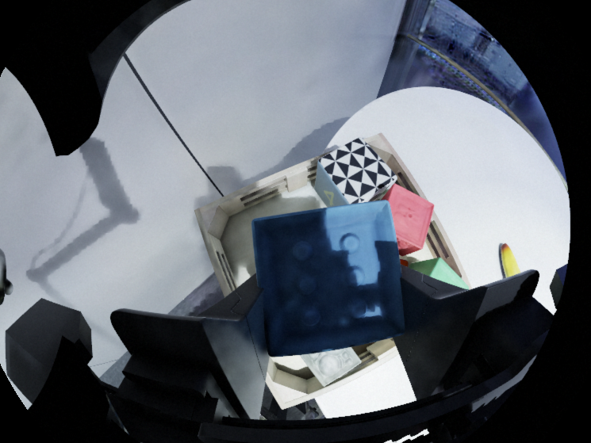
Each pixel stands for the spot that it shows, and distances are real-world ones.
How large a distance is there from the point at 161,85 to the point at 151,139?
0.431 ft

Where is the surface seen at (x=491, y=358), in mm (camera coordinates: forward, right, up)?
(33, 48, -34)

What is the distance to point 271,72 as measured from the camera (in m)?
0.515

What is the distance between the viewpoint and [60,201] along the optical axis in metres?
0.304

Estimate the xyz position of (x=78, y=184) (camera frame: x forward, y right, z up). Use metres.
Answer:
(0.324, -0.465, 0.079)

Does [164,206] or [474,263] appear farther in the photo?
[164,206]

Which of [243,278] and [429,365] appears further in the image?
[243,278]

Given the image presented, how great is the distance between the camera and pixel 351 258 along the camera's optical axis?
8.4cm

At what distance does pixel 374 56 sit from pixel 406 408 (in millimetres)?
1077

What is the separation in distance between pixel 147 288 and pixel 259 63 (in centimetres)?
99.6

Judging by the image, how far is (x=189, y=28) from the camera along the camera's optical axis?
279 millimetres

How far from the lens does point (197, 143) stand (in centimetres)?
53.5

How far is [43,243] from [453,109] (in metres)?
1.043

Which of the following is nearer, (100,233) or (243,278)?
(243,278)

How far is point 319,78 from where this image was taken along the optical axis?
26.20 inches

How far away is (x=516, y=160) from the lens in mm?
364

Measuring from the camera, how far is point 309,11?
0.400m
